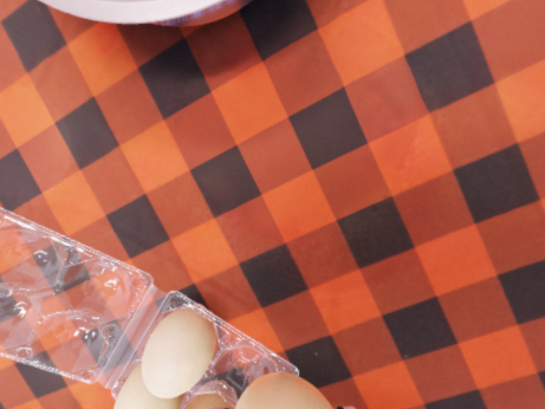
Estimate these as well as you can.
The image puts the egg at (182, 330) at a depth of 14 cm.
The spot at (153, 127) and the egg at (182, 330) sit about 14 cm from each other.
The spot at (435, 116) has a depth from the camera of 17 cm.
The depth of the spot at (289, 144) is 18 cm.
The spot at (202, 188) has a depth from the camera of 18 cm.
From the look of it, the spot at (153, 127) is 18 cm from the camera.
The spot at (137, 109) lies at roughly 18 cm from the camera.
